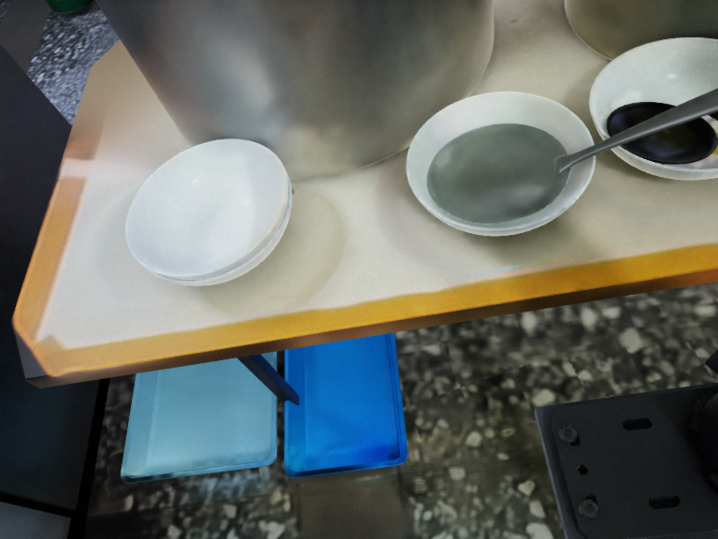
What's the range from the camera to the white bowl located at (229, 219) (mm)? Don't use digits.
Six hundred one millimetres.

What's the range from the camera to the spot at (236, 425) (mm)? Don't use digits.
One thousand one hundred fifty millimetres.

What's the range from the camera to the spot at (418, 499) (mm)? Don't use digits.
One thousand six millimetres.

What's the range from the camera to the spot at (557, 304) (mm)? Don't use digits.
Five hundred ten millimetres.

What's the range from the camera to the spot at (484, 517) (mm)? Don't use digits.
Nine hundred sixty-eight millimetres.

What's the range from the camera to the spot at (390, 376) (mm)? Don't use digits.
One thousand one hundred thirty-five millimetres.

